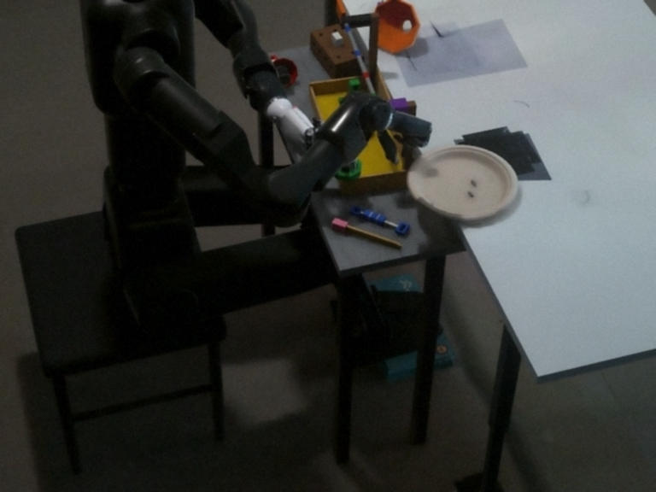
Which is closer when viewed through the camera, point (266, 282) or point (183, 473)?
point (266, 282)

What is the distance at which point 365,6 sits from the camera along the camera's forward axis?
10.365 ft

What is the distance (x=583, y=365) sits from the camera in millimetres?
2424

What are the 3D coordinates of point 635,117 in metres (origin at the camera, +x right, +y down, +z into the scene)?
(0.655, -0.274, 2.897)

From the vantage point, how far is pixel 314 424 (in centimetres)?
324.2

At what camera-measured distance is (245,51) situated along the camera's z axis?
2.809 metres

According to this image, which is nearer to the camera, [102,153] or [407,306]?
[407,306]

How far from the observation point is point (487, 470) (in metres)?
2.890

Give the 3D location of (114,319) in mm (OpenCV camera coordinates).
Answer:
(-458, 156, 2910)

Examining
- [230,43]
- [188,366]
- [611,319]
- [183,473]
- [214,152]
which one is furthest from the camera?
[188,366]

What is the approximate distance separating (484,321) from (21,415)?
46.23 inches

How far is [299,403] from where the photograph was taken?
328.3cm

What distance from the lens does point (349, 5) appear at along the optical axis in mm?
3161

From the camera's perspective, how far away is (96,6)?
2439mm

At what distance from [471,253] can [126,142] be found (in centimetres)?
71.1

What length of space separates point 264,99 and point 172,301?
0.458 metres

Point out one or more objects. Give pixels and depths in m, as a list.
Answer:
- wooden bar [366,235]: 2.708 m
